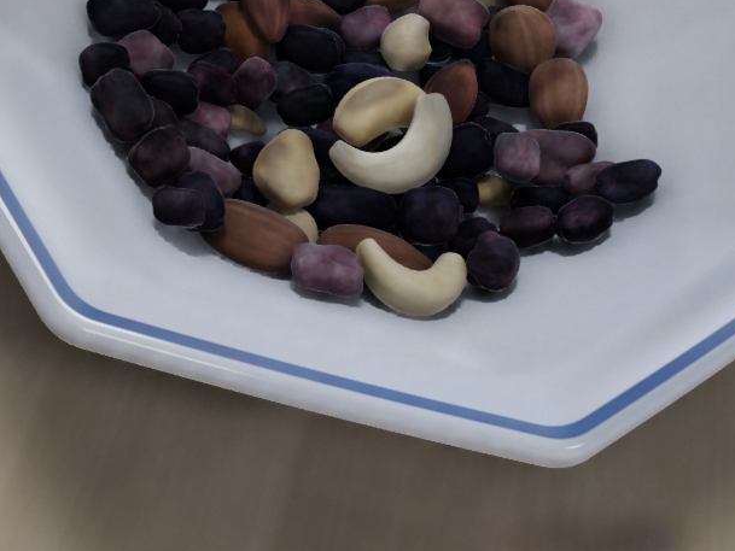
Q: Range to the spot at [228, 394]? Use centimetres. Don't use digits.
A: eighteen centimetres
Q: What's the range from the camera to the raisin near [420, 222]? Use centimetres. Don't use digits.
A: nineteen centimetres
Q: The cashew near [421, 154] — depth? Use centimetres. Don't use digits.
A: nineteen centimetres
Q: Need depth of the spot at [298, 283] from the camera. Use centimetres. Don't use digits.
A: seventeen centimetres
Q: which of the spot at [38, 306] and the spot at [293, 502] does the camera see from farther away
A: the spot at [293, 502]
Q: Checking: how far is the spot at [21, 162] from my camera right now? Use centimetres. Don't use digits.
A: fourteen centimetres
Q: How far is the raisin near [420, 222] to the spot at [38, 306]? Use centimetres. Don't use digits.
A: eight centimetres
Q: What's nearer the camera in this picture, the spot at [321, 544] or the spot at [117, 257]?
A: the spot at [117, 257]
